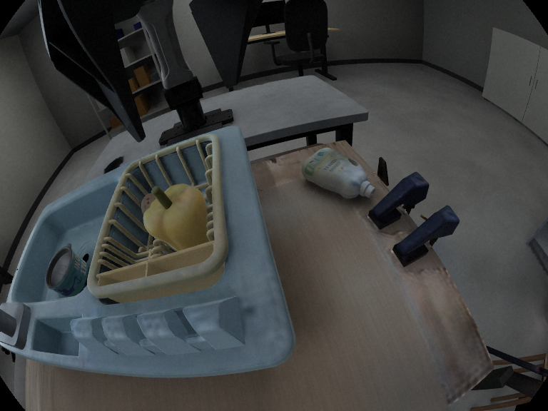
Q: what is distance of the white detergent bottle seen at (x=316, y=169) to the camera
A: It's 0.268 m away.
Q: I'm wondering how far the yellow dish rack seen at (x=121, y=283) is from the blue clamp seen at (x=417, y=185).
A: Close to 0.281 m.
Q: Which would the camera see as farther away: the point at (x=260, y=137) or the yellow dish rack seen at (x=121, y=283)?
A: the point at (x=260, y=137)
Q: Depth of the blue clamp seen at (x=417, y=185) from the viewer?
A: Depth: 0.202 m.
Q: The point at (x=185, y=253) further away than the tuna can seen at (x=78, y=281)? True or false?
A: False.
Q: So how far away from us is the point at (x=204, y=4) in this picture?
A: Its depth is about 0.101 m.
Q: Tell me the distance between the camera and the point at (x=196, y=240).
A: Roughly 0.156 m.
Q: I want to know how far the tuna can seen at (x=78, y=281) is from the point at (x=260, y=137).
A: My estimate is 0.409 m.
